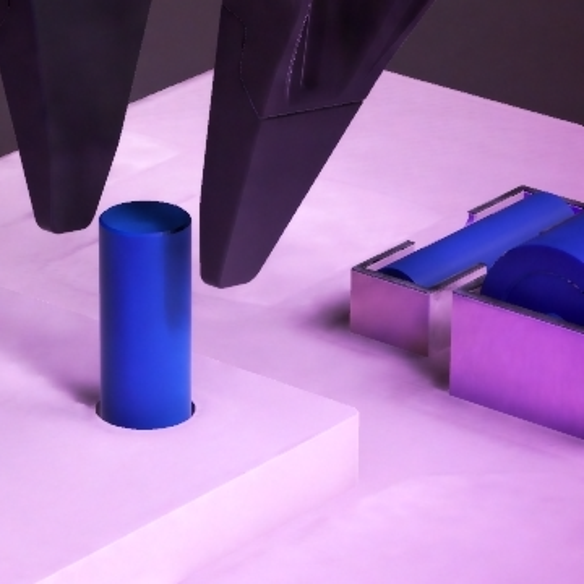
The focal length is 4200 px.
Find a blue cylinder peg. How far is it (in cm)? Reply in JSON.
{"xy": [133, 334], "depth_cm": 71.6}
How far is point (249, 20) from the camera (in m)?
0.677
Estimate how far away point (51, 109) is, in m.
0.716
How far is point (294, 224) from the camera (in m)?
0.842
